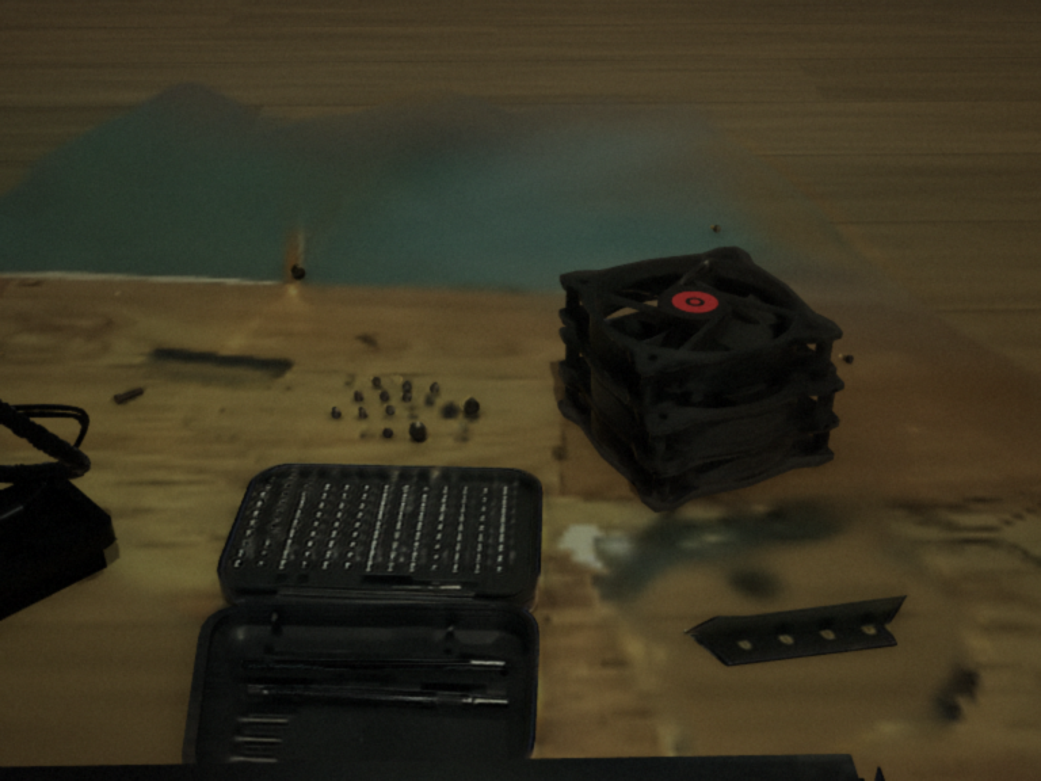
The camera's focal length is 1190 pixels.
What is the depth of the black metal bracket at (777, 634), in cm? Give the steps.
Actual span ≈ 9.3 cm
Opposite edges: (698, 644), (890, 622)
Span in the image = √((890 − 698)² + (644 − 622)²) = 193 px
Depth = focal length × actual span ÷ span in the image = 1190 × 9.3 ÷ 193 = 57.3 cm
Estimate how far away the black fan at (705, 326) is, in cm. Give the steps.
Actual span ≈ 12.7 cm
Opposite edges: (585, 347), (811, 309)
Span in the image = √((811 − 585)² + (347 − 309)²) = 229 px
Depth = focal length × actual span ÷ span in the image = 1190 × 12.7 ÷ 229 = 66.0 cm
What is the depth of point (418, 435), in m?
0.69
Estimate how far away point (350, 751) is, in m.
0.49
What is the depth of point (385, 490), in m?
0.63
